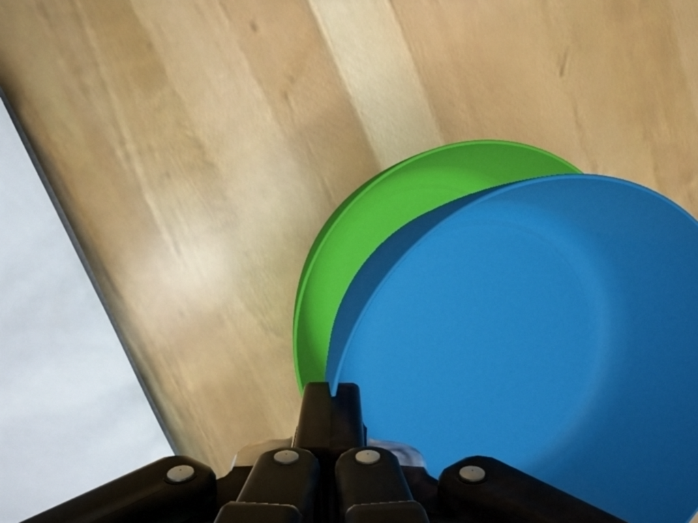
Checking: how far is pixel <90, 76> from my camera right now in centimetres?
22.8cm
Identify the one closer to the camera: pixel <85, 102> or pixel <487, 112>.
pixel <85, 102>
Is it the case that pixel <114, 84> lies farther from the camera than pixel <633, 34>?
no
